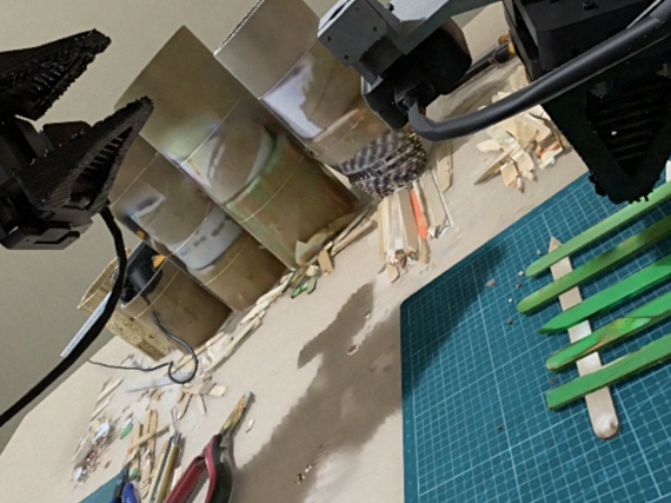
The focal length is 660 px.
The actual distance between the red handled pliers at x=221, y=480 and the point at x=660, y=355 is close to 290 mm.
The blue nippers at x=127, y=495 has a depth from the camera of 543 mm.
The point at x=135, y=108 and the blue nippers at x=127, y=495 sit about 349 mm from each other.
A straight line from the point at x=456, y=332 to the point at x=617, y=304 would be 98 mm long.
